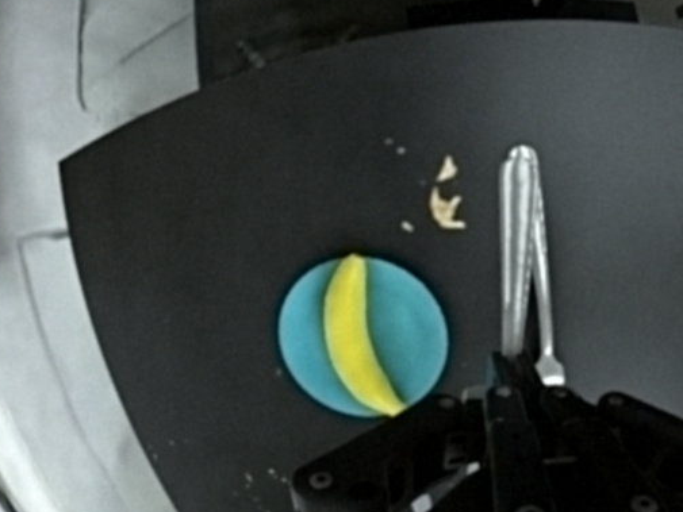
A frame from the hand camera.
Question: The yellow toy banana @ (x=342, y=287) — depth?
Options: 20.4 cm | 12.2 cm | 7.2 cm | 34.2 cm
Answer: 20.4 cm

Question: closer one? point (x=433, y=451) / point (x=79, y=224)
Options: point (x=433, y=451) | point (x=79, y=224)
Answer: point (x=433, y=451)

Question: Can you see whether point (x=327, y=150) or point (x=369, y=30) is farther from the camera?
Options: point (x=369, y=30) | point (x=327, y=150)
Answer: point (x=369, y=30)

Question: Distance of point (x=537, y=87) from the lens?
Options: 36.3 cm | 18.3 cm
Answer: 18.3 cm

